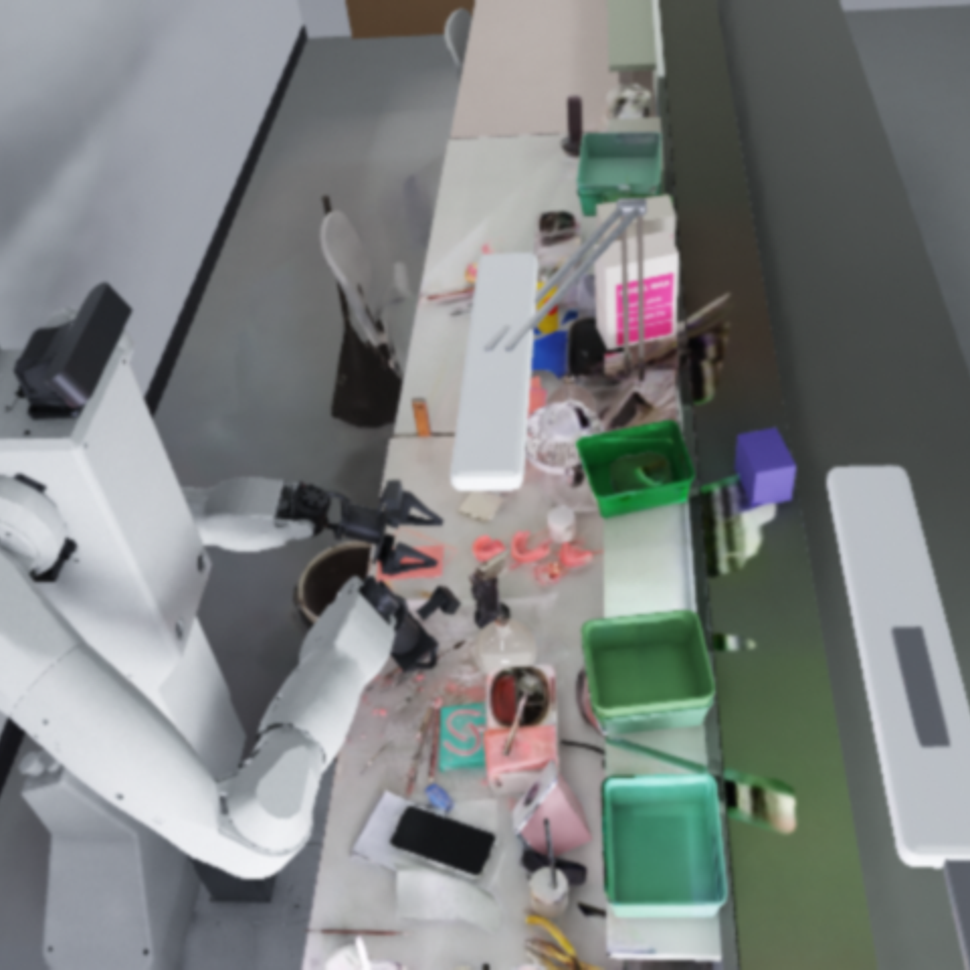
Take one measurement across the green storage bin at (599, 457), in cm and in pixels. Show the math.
True size ≈ 17.6 cm
Edge pixels: (588, 478), (688, 457)
Apparent size = √((688 - 588)² + (478 - 457)²) = 102 px
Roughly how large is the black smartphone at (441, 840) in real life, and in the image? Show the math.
True size ≈ 15.0 cm
Edge pixels: (396, 824), (490, 858)
Apparent size = √((490 - 396)² + (858 - 824)²) = 100 px
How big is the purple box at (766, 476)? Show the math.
True size ≈ 12.1 cm
Edge pixels: (757, 430), (772, 502)
Apparent size = √((772 - 757)² + (502 - 430)²) = 74 px
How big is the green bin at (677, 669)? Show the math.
True size ≈ 17.1 cm
Edge pixels: (586, 669), (707, 655)
Apparent size = √((707 - 586)² + (669 - 655)²) = 122 px
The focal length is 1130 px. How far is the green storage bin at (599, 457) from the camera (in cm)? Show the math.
Distance from the camera = focal length · true size / apparent size = 1130 · 17.6 / 102 = 195.0 cm
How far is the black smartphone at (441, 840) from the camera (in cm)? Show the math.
Distance from the camera = focal length · true size / apparent size = 1130 · 15.0 / 100 = 169.5 cm
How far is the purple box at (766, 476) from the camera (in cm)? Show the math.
Distance from the camera = focal length · true size / apparent size = 1130 · 12.1 / 74 = 184.8 cm
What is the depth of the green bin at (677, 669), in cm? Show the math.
Distance from the camera = focal length · true size / apparent size = 1130 · 17.1 / 122 = 158.4 cm
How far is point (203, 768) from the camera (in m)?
1.282
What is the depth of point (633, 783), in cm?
148.8
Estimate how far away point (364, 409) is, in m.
3.480
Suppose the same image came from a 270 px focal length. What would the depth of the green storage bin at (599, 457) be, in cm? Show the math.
Distance from the camera = focal length · true size / apparent size = 270 · 17.6 / 102 = 46.6 cm
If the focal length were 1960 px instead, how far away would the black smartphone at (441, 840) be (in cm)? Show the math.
Distance from the camera = focal length · true size / apparent size = 1960 · 15.0 / 100 = 294.0 cm
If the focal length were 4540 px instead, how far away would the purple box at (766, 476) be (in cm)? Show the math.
Distance from the camera = focal length · true size / apparent size = 4540 · 12.1 / 74 = 742.4 cm
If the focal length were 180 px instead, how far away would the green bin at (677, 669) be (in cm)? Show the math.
Distance from the camera = focal length · true size / apparent size = 180 · 17.1 / 122 = 25.2 cm
